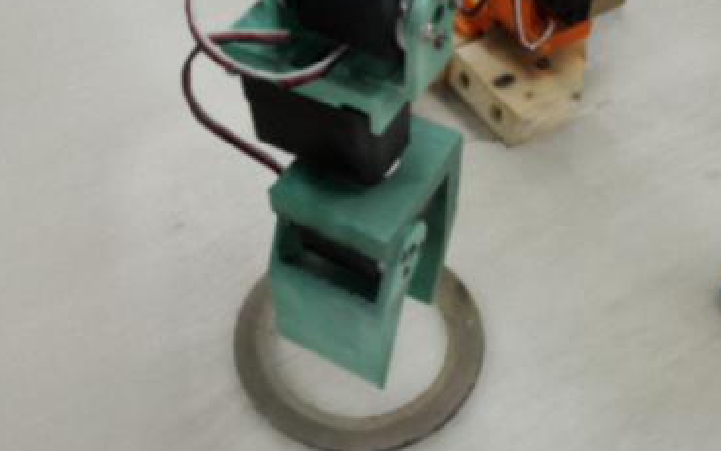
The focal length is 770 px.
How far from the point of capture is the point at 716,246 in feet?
1.158

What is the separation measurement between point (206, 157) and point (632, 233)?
0.213m

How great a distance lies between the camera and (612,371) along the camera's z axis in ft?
1.035

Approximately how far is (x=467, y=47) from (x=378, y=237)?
0.725ft

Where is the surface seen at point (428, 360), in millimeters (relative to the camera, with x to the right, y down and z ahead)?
(28, 56, 321)

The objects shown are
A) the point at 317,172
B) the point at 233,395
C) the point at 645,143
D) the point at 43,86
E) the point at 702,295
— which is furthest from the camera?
the point at 43,86

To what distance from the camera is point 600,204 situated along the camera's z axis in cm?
37.0

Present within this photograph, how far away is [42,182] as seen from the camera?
1.272 ft

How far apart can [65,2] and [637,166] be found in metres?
0.355

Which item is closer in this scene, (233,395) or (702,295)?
(233,395)

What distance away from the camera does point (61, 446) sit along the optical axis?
302mm

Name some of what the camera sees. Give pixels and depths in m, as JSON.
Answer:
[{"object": "grey ring", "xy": [467, 323], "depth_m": 0.327}]

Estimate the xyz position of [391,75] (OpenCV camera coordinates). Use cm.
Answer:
(0.8, -3.8, 19.2)

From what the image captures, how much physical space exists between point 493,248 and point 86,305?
18.4 cm

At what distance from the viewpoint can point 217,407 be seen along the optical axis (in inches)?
12.22

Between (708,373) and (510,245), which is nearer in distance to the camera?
(708,373)

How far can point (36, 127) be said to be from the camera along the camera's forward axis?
412 millimetres

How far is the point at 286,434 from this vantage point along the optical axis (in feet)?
0.983
